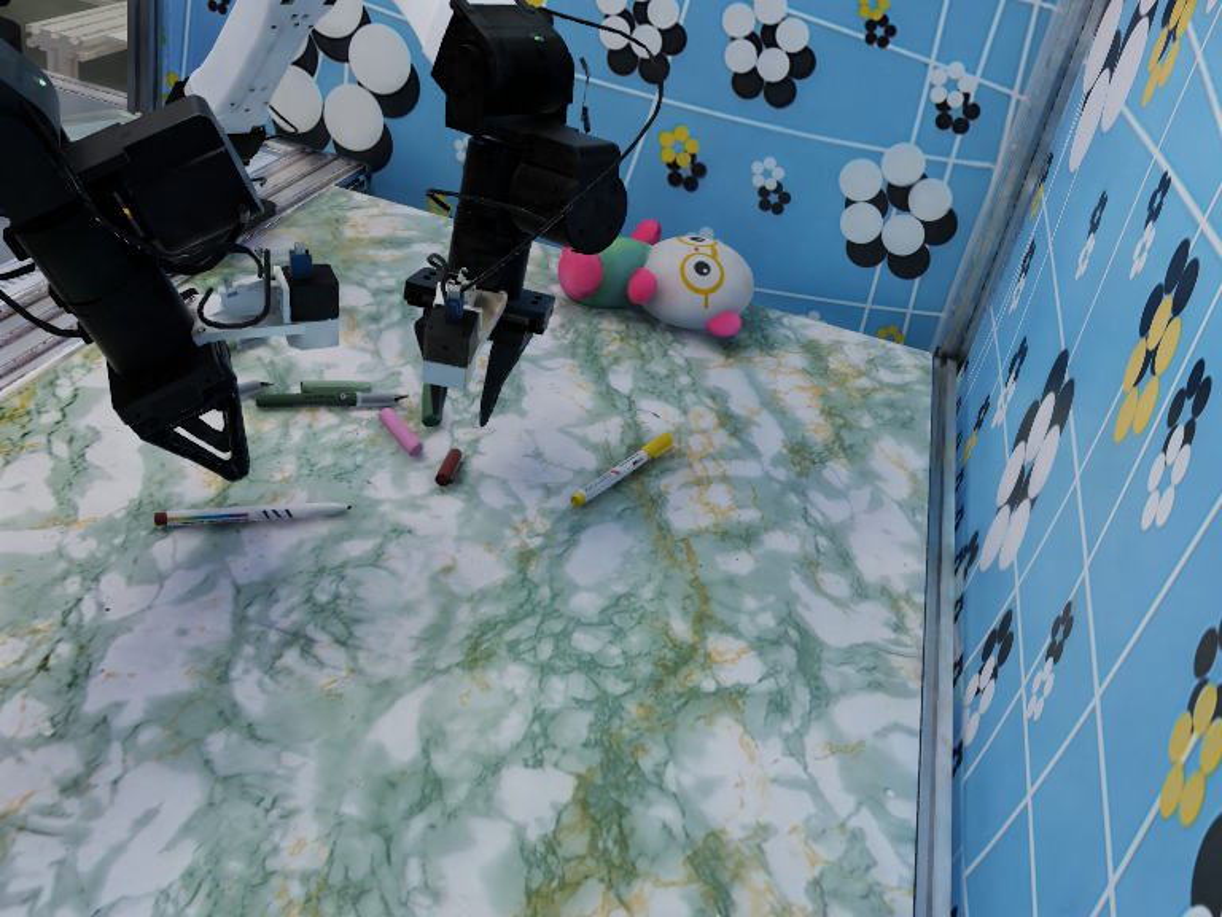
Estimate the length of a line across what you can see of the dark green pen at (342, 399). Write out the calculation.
Real span ≈ 12.0 cm
Edges: (254, 401), (404, 398)
Span in the image = √((404 − 254)² + (401 − 398)²) = 150 px
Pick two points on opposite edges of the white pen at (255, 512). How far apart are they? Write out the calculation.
Real span ≈ 13.2 cm
Edges: (154, 519), (351, 507)
Span in the image = √((351 − 154)² + (519 − 507)²) = 197 px
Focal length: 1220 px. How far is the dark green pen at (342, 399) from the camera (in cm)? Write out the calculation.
Distance from the camera = focal length × real span ÷ span in the image = 1220 × 12.0 ÷ 150 = 97.6 cm
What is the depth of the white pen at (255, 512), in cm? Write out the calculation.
Distance from the camera = focal length × real span ÷ span in the image = 1220 × 13.2 ÷ 197 = 81.7 cm
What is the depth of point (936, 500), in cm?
110.6
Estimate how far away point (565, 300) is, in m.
1.27
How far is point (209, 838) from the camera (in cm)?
61.7
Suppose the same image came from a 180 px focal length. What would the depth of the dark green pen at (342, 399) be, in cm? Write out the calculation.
Distance from the camera = focal length × real span ÷ span in the image = 180 × 12.0 ÷ 150 = 14.4 cm
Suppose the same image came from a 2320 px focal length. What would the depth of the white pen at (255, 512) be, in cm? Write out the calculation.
Distance from the camera = focal length × real span ÷ span in the image = 2320 × 13.2 ÷ 197 = 155.5 cm
